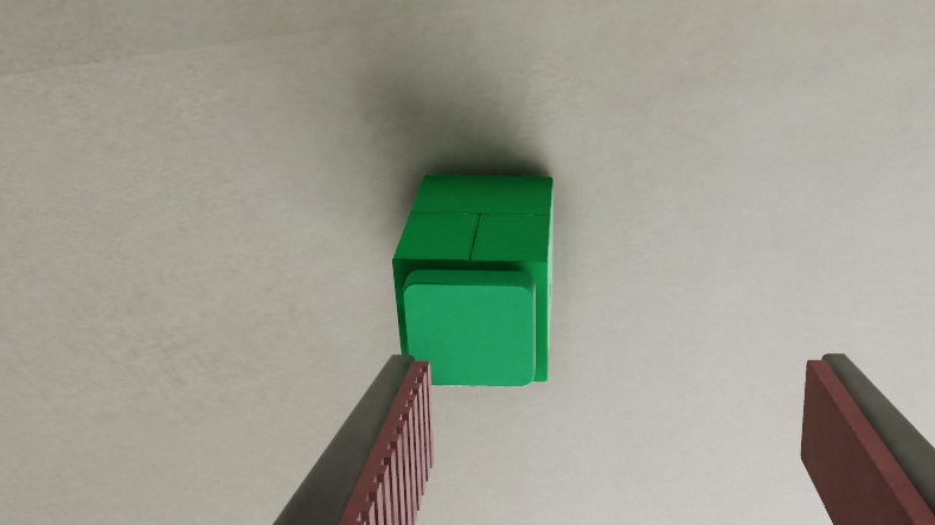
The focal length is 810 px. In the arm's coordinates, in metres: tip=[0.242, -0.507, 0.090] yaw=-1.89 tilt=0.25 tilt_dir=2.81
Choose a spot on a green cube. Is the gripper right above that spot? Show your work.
Green cube: at (480, 308)
Spot straight below the gripper: (605, 223)
Gap right in the image ~ -0.027 m
Gap up in the image ~ 0.005 m (as if seen from straight overhead; perspective puts the point's pixel below the landing spot)
Image right, in the arm's axes = (cos(yaw), sin(yaw)) = (cos(-1.89), sin(-1.89)) = (-0.314, -0.949)
Image up, in the arm's axes = (-sin(yaw), cos(yaw)) = (0.949, -0.314)
Move = gap right * image right + gap up * image up = -0.027 * (-0.314, -0.949) + 0.005 * (0.949, -0.314) = (0.013, 0.024) m
Target = tip + move = (0.242, -0.507) + (0.013, 0.024) = (0.255, -0.483) m
Distance to move = sqrt(0.013**2 + 0.024**2) = 0.027 m
Lined up (within 0.02 m)? 0.027 >= 0.02, so no
